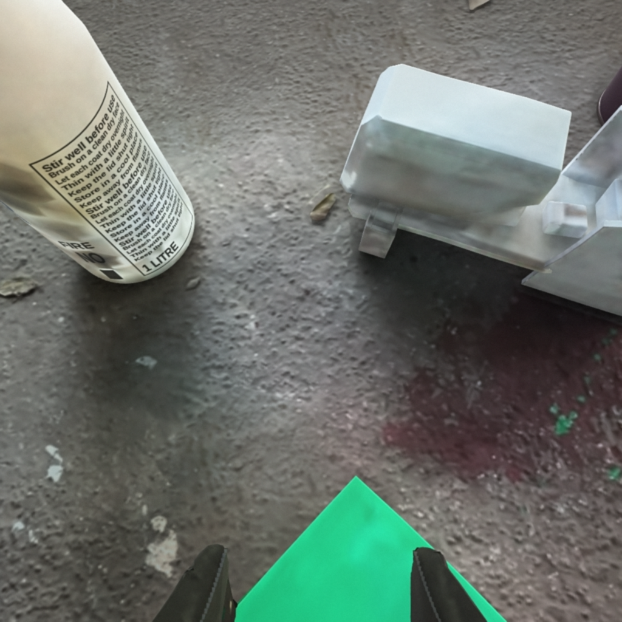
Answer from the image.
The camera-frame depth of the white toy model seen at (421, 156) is 0.284 meters.
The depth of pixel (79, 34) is 0.236 meters.
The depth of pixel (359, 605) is 0.153 meters.
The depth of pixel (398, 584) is 0.156 meters.
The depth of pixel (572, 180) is 0.341 meters.
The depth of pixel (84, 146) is 0.251 meters.
